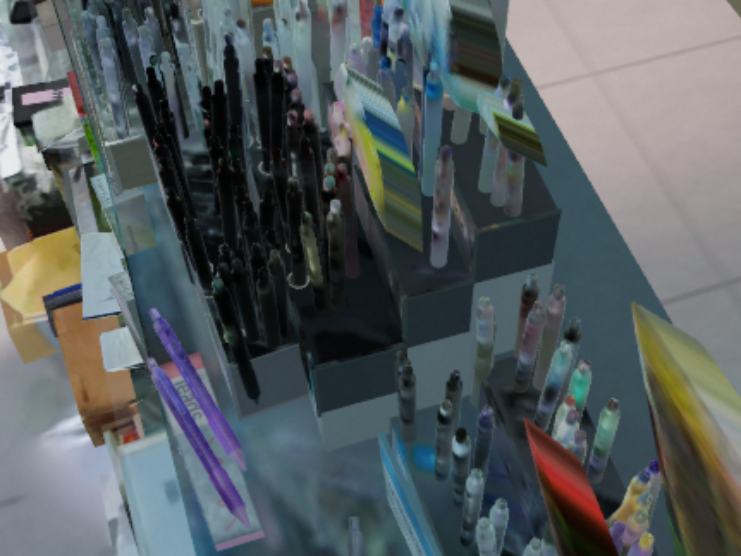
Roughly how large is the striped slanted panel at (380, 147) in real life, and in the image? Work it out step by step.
Real size ≈ 10.8 cm
Edge pixels: (355, 70), (413, 247)
Apparent size = √((413 − 355)² + (247 − 70)²) = 186 px
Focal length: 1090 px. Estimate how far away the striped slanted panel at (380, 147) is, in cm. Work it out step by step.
Depth = focal length × real size ÷ apparent size = 1090 × 10.8 ÷ 186 = 63.3 cm
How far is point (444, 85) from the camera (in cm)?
59.3
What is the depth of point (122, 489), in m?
1.40
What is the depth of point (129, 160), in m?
0.84
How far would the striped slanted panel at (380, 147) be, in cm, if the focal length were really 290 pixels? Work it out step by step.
Depth = focal length × real size ÷ apparent size = 290 × 10.8 ÷ 186 = 16.8 cm
